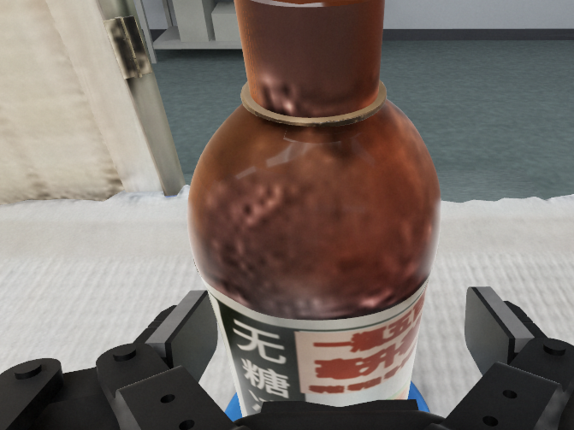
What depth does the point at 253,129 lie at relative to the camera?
0.291 feet

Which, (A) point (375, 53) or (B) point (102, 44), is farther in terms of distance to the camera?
(B) point (102, 44)

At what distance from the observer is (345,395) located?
0.366ft

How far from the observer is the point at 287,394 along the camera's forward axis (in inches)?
4.54

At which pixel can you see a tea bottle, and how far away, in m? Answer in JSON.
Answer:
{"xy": [344, 215], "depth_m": 0.083}

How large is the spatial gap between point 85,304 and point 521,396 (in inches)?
11.19

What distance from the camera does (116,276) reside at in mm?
317

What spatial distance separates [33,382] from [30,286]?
0.246 meters

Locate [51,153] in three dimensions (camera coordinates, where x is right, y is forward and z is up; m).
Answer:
(-0.192, 0.386, 0.051)

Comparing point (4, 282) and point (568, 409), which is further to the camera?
point (4, 282)

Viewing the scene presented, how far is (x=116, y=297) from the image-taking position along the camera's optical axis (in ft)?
0.989

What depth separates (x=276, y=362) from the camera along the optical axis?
0.352 feet

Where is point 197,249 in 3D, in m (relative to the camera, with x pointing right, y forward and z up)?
(-0.020, 0.101, -0.008)

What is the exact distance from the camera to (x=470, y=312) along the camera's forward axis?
0.134 m

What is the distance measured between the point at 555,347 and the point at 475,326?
0.126 ft

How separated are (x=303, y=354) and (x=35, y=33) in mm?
332

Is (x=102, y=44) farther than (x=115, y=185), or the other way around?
(x=115, y=185)

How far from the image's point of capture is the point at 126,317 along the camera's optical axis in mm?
287
